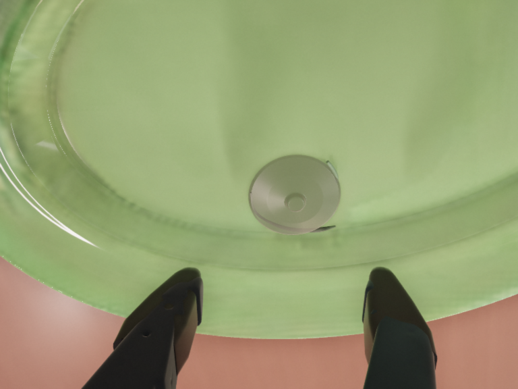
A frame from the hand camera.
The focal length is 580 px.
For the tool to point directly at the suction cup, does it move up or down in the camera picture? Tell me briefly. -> It's up.
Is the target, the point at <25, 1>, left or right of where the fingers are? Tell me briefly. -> From what I can see, left.
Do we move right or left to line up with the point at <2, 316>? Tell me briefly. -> I'm going with left.
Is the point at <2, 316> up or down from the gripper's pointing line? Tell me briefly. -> Go down.
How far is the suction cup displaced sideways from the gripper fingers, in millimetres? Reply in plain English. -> 8 mm to the right to line up with the suction cup.
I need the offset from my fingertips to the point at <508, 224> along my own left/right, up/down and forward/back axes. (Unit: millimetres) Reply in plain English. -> 74 mm to the right, 0 mm up and 27 mm forward, gripper frame.
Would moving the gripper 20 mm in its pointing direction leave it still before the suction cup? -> Yes.
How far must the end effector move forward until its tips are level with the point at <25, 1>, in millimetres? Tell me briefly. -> Approx. 23 mm.
